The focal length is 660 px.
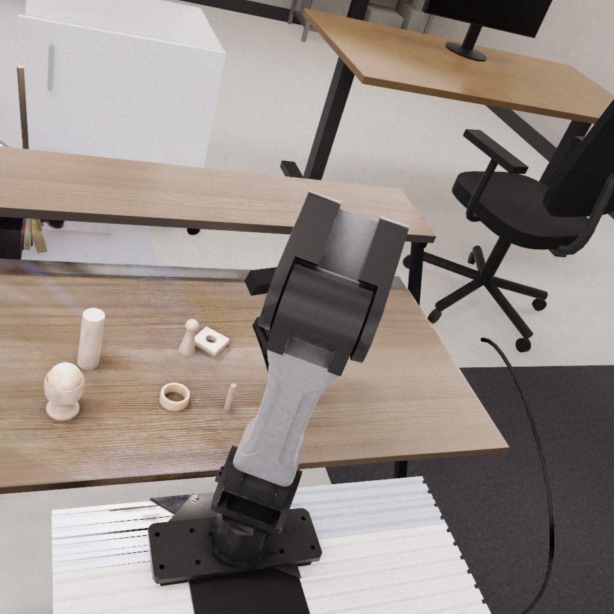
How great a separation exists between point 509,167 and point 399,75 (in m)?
0.597

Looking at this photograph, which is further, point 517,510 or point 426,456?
point 517,510

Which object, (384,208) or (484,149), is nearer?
(384,208)

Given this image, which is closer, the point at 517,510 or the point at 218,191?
the point at 218,191

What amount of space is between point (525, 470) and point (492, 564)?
0.404 m

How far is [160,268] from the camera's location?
3.807 feet

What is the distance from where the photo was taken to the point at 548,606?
1.682 m

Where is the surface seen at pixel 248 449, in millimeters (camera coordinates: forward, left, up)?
(653, 58, -141)

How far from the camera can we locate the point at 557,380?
97.57 inches

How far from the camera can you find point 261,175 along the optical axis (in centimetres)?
124.0

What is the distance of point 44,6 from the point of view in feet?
6.670

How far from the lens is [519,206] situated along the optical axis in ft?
8.028

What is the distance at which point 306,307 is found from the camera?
20.07 inches

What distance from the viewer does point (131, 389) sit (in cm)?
91.9

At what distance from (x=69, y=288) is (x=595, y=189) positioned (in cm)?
181.5

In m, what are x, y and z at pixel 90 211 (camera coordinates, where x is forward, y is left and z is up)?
(0.994, 0.326, 0.144)

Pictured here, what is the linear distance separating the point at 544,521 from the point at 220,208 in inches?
55.00

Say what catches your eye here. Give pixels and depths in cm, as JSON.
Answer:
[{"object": "white square plate", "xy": [222, 341], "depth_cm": 103.6}, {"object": "light wooden peg doll", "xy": [189, 338], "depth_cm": 98.8}, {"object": "light cylinder", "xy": [94, 336], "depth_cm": 89.1}, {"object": "light wooden egg cup", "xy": [68, 400], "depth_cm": 82.2}, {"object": "light wooden ring", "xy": [176, 406], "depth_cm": 90.4}]
